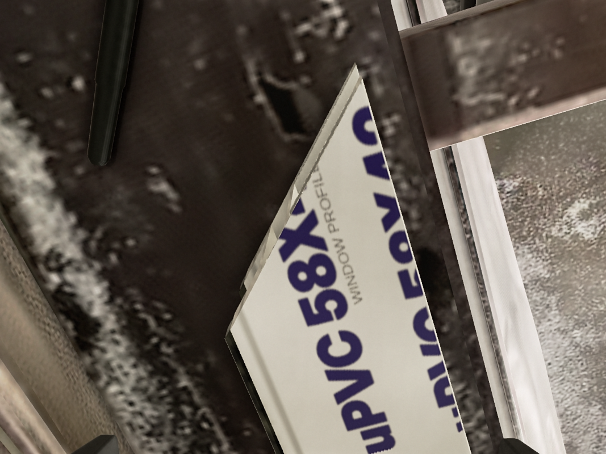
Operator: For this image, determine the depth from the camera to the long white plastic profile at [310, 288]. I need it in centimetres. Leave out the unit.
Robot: 16.1
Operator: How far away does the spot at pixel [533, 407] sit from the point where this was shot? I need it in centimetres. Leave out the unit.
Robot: 70.6
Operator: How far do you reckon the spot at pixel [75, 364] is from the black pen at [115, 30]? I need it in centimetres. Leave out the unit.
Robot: 12.0
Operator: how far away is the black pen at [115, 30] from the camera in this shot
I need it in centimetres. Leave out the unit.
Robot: 17.0
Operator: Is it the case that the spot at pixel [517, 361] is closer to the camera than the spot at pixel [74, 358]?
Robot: no
